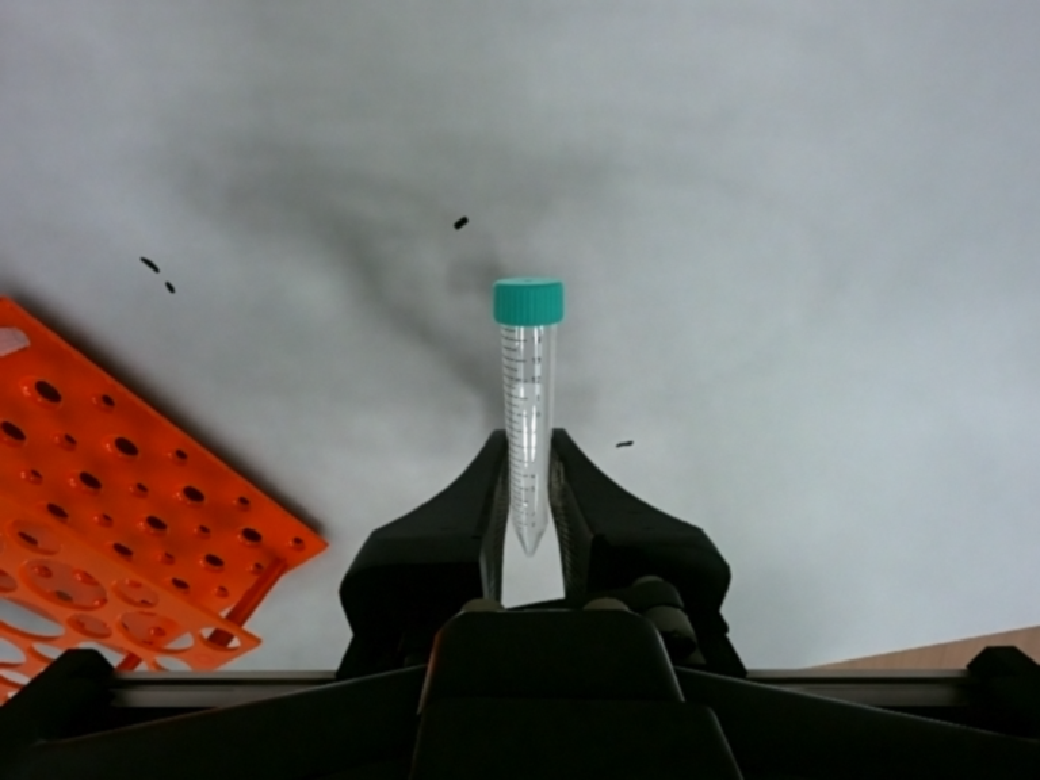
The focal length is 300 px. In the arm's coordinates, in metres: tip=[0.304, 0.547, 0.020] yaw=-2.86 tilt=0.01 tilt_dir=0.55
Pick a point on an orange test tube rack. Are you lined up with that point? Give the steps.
Orange test tube rack: at (96, 538)
Spot straight below the gripper: (527, 414)
Error right in the picture ≈ -0.246 m
Error up in the picture ≈ -0.072 m
Picture right, in the arm's axes = (cos(yaw), sin(yaw)) = (cos(-2.86), sin(-2.86)) = (-0.961, -0.278)
Picture up, in the arm's axes = (-sin(yaw), cos(yaw)) = (0.278, -0.961)
Move = error right × picture right + error up × picture up = -0.246 × (-0.961, -0.278) + (-0.072) × (0.278, -0.961) = (0.216, 0.138) m
Target = tip + move = (0.304, 0.547) + (0.216, 0.138) = (0.520, 0.685) m
Length of the move = √(0.216² + 0.138²) = 0.256 m
Lined up (within 0.02 m)? 0.256 ≥ 0.02, so no
